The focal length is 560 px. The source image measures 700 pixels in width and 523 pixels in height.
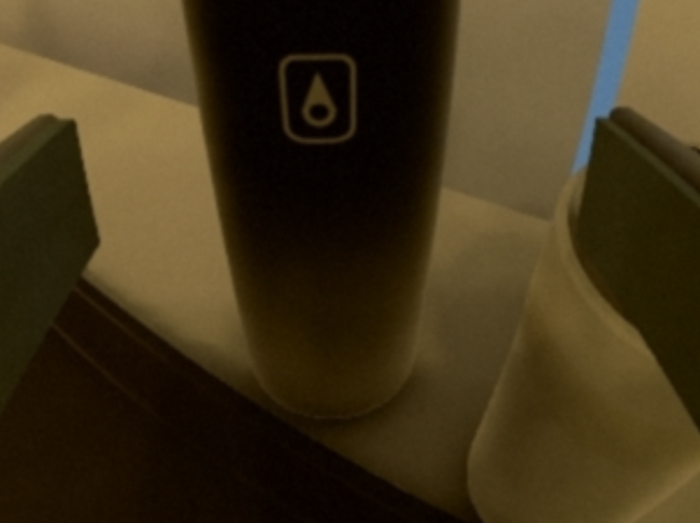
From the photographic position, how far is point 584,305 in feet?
0.340

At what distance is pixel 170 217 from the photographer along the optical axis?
1.017ft

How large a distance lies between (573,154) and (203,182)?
26.2cm

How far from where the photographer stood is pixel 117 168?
0.341 m

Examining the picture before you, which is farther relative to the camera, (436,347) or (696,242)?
(436,347)

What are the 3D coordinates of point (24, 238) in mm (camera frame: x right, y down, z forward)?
(-39, -1, 59)

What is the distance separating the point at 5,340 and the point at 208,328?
0.206 metres

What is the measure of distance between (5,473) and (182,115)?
27.8 centimetres

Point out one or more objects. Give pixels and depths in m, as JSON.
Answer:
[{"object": "bottle", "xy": [315, 249], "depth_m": 0.150}]

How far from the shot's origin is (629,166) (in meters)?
0.066

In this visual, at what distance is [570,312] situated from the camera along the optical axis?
0.109 m

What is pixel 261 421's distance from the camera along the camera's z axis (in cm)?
20.4

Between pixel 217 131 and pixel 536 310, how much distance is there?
90 millimetres

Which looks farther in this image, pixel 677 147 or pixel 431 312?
pixel 431 312

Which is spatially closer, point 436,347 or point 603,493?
point 603,493

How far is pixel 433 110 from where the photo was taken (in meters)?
0.133

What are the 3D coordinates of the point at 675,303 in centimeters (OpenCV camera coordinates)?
(3.7, 0.6, 5.7)

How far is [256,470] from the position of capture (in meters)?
0.203
